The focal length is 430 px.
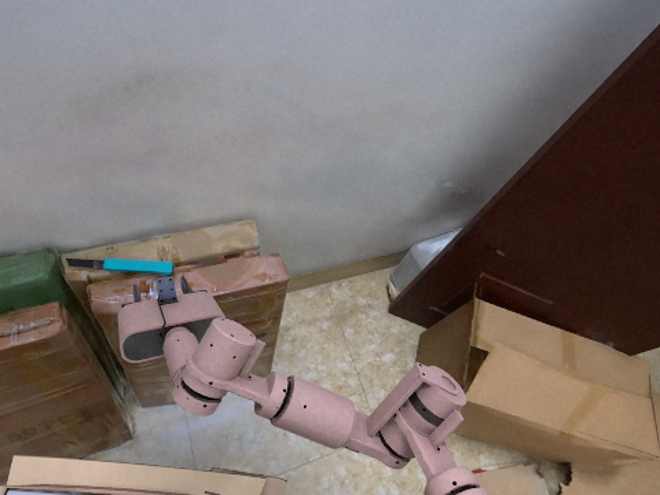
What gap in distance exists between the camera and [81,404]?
3.571 ft

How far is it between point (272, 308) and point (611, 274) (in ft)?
3.003

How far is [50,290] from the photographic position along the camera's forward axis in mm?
891

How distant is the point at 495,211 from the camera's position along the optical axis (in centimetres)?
107.0

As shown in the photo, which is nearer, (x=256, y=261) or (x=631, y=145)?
(x=631, y=145)

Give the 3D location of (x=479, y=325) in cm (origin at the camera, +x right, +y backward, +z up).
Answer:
(48.0, -134.1, -24.9)

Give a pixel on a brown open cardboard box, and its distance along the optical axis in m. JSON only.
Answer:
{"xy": [542, 378], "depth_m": 1.298}

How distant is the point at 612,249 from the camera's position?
104.6cm

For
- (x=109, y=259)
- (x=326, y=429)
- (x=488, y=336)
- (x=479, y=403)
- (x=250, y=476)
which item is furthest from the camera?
(x=488, y=336)

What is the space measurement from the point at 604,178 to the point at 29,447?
1527mm

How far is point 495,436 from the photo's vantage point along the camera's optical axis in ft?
4.891

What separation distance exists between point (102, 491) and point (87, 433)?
530 millimetres

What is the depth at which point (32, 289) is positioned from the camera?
0.870m

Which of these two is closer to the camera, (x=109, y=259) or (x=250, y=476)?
(x=250, y=476)

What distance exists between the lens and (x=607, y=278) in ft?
3.744

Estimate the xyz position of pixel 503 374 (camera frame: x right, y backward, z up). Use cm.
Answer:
(53.1, -127.0, -38.7)

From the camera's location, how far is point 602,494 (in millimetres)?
1492

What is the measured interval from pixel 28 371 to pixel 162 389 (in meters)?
0.438

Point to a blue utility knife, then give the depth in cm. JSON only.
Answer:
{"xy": [168, 267], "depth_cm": 94.1}
